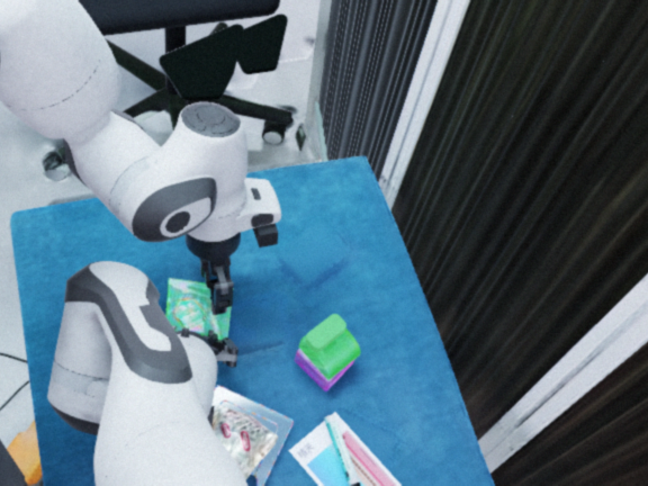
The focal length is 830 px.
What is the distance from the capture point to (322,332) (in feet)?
3.752

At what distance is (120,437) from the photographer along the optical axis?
0.683m

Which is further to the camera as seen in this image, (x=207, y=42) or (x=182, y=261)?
(x=207, y=42)

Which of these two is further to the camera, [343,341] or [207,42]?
[207,42]

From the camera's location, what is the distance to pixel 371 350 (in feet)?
4.044

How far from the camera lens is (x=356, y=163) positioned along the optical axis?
139.4 centimetres

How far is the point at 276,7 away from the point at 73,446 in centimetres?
110.8

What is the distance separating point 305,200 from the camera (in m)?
1.343

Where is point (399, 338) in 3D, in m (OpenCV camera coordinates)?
(0.114, 0.143, 1.250)

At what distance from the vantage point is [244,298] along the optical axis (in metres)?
1.242

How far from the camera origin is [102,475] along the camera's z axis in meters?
0.674

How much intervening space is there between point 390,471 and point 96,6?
114.2 cm

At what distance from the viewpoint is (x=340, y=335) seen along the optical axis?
1162 millimetres

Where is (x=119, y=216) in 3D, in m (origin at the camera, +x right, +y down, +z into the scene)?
(-0.235, -0.030, 0.950)

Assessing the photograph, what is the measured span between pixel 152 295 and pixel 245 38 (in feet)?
3.298

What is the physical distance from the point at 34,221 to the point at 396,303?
1.857ft
